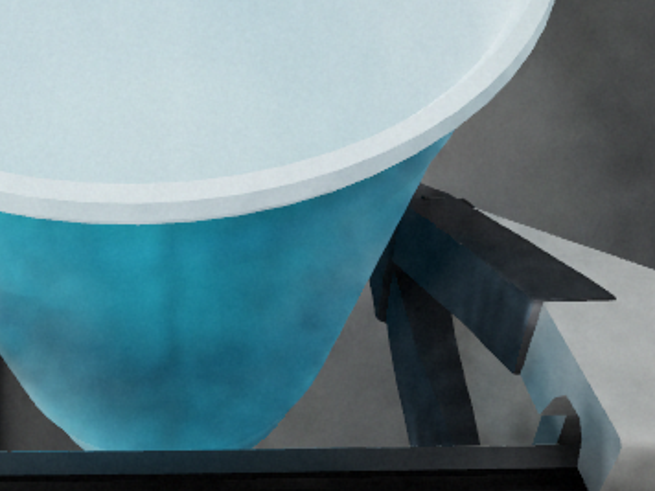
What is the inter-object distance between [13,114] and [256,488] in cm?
8.9

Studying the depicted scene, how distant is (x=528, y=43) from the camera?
0.086 metres

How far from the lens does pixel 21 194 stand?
0.219 ft

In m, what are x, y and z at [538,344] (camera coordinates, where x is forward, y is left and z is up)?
(0.102, -0.024, -0.011)

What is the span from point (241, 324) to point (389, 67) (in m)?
0.055

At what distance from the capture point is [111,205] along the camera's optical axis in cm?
6.8

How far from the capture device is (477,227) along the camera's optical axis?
13.1cm

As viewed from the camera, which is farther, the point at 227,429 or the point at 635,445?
the point at 227,429

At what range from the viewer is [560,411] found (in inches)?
3.97

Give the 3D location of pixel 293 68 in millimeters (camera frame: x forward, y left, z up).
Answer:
(157, 7, 32)

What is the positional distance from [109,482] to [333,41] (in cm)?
8.8

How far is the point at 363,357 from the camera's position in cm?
31.0

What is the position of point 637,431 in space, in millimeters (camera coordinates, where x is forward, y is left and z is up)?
(85, -29, -18)

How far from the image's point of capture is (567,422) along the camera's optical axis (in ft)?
0.340

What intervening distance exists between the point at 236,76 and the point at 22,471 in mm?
97

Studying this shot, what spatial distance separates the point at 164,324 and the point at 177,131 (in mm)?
84

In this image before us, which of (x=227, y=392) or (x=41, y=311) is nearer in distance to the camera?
(x=41, y=311)

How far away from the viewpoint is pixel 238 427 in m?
0.147

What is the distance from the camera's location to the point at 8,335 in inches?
4.37

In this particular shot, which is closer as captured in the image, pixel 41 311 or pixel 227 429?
pixel 41 311

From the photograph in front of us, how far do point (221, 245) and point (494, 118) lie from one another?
0.243 metres
